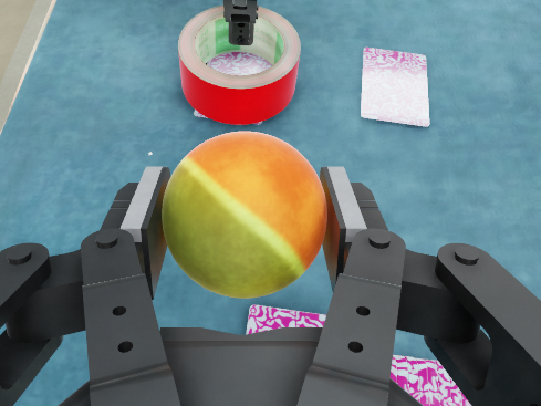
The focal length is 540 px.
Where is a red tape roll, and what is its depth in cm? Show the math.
Position in the image: (232, 102)
Endpoints: (179, 63), (298, 67)
Apparent size = sqrt((298 - 179)^2 + (67 - 63)^2) = 119 px
True size: about 9.5 cm
Depth = focal length * true size / apparent size = 540 * 9.5 / 119 = 43.1 cm
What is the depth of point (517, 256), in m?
0.385
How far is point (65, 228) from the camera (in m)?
0.386
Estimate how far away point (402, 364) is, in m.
0.334
